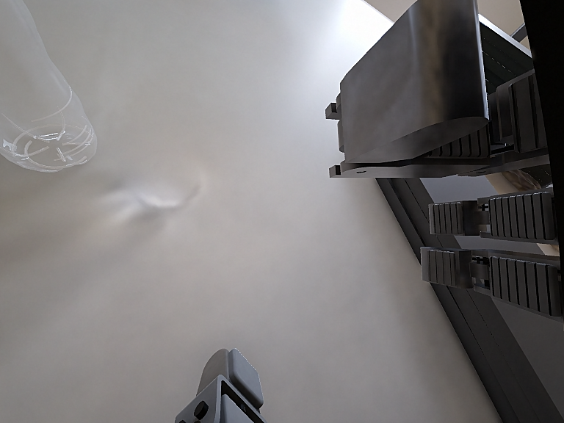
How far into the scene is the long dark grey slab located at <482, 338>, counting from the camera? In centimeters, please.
21.0 cm
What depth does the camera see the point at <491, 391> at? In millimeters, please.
206 mm
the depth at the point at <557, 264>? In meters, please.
0.083 m
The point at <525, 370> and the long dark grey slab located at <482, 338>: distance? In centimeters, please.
3.2 cm
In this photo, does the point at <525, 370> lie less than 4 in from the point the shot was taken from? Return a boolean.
False
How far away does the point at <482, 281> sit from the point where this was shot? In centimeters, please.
20.9 cm
